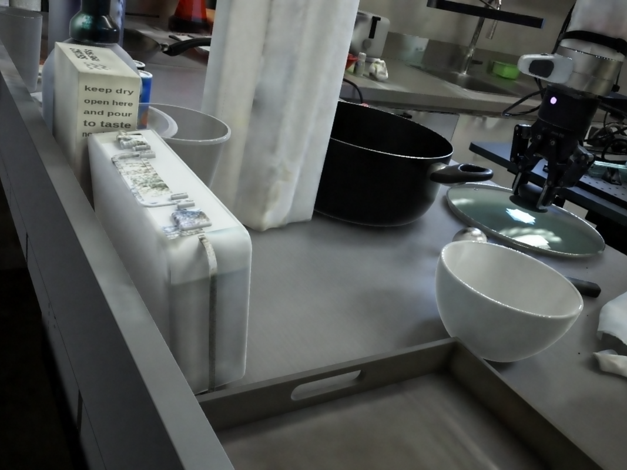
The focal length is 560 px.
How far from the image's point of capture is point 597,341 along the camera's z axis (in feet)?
1.957

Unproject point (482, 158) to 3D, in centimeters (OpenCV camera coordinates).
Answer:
(63.8, -29.0, 212.4)

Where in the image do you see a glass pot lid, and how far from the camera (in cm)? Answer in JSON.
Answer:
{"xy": [521, 224], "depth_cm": 80.3}

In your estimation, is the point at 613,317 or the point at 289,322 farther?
the point at 613,317

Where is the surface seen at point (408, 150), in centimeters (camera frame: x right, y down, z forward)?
(14.9, -13.3, 87.7)

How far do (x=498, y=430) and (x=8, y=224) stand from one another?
1.929m

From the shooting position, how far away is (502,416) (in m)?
0.433

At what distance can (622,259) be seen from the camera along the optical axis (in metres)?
0.836

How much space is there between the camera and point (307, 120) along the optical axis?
61.3 centimetres

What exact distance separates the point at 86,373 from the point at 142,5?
1717 mm

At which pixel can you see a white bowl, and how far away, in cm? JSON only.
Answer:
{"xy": [508, 303], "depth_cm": 56.7}

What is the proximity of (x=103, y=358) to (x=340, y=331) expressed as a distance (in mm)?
237

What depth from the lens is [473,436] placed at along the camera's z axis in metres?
0.414

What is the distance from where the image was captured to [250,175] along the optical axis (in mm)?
628

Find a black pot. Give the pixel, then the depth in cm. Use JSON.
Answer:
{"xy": [398, 173], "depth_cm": 68.4}

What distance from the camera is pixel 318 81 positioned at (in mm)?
597

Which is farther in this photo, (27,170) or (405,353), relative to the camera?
(27,170)

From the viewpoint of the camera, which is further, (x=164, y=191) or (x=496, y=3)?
(x=496, y=3)

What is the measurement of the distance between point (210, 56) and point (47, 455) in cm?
119.5

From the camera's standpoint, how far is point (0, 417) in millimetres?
1447
